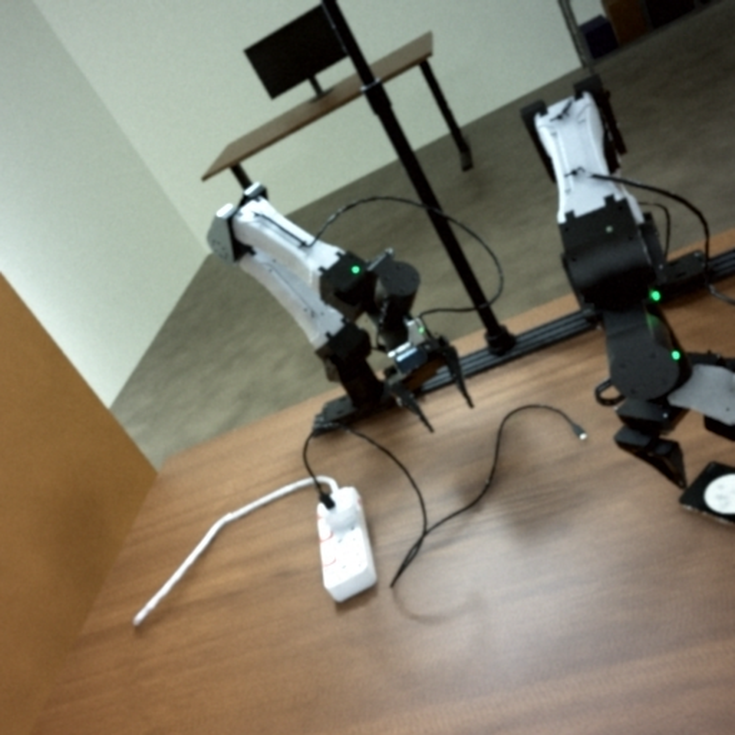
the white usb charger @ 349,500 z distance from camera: 106.6 centimetres
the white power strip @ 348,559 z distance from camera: 100.7 centimetres
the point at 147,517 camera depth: 144.9 centimetres
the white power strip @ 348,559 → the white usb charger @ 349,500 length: 9.0 centimetres
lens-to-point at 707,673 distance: 68.1 centimetres
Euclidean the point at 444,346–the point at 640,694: 50.7 centimetres
